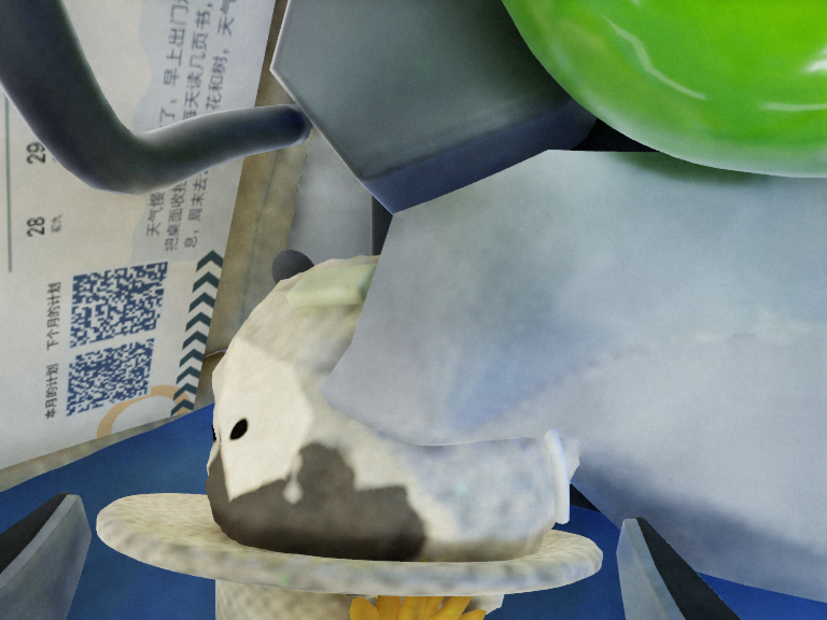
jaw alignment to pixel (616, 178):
right: 3.6 centimeters, up: 5.4 centimeters
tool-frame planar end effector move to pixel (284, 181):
left: 2.2 centimeters, up: 2.8 centimeters
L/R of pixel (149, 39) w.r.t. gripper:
left
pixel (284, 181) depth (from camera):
16.1 centimeters
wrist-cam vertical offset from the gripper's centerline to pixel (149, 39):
up: 6.6 centimeters
